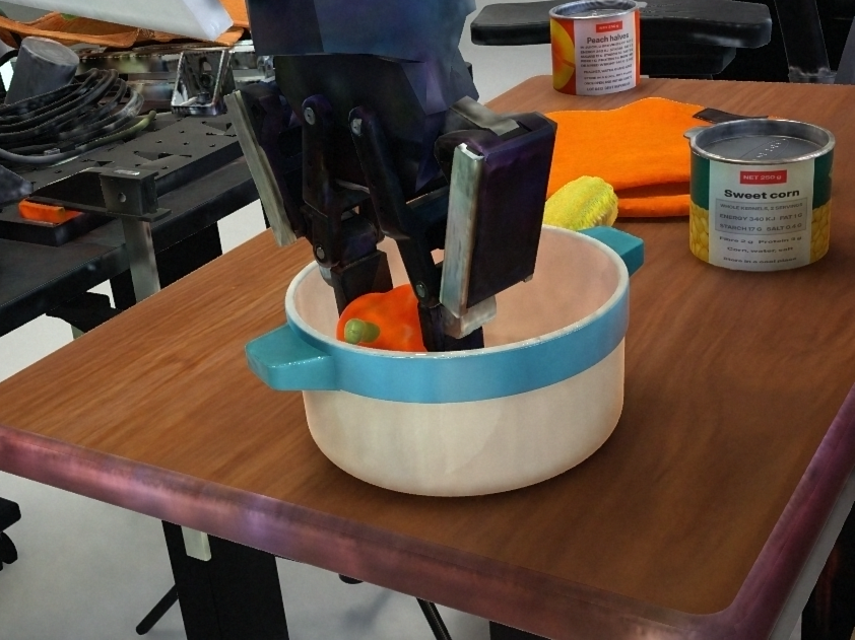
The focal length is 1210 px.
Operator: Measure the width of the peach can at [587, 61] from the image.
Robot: 6.3 cm, roughly.
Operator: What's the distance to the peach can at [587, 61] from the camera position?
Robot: About 87.3 cm from the camera.
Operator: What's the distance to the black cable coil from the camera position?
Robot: About 87.2 cm from the camera.
